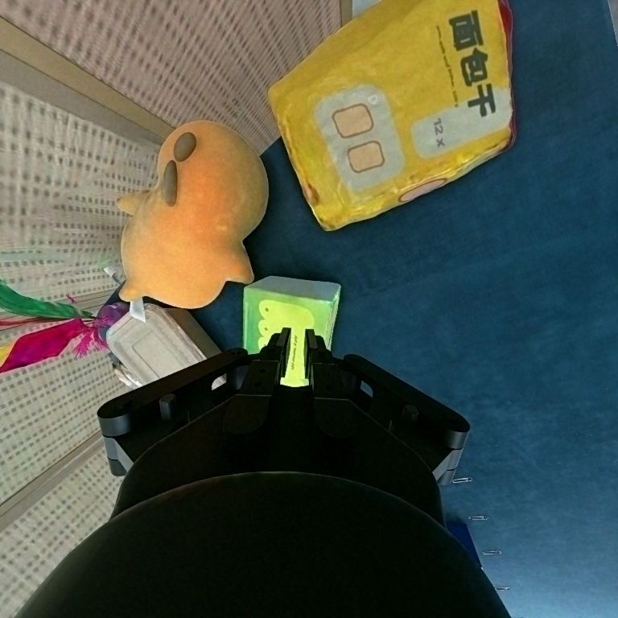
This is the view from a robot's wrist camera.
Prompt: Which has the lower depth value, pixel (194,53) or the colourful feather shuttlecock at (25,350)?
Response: colourful feather shuttlecock at (25,350)

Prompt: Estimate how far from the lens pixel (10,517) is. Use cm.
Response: 49.7

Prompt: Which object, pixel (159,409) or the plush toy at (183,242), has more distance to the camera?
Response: plush toy at (183,242)

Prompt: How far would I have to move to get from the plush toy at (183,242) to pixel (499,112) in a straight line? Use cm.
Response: 27.4

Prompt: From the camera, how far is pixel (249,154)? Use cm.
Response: 18.1

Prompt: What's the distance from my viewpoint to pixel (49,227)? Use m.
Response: 0.368

